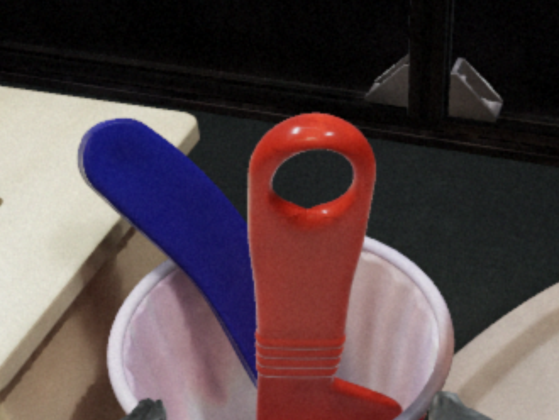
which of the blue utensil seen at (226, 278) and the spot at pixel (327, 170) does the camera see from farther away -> I think the spot at pixel (327, 170).
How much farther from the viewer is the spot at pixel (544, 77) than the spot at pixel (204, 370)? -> 18.6 centimeters, approximately.
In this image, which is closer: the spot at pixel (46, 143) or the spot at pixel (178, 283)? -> The spot at pixel (178, 283) is in front.
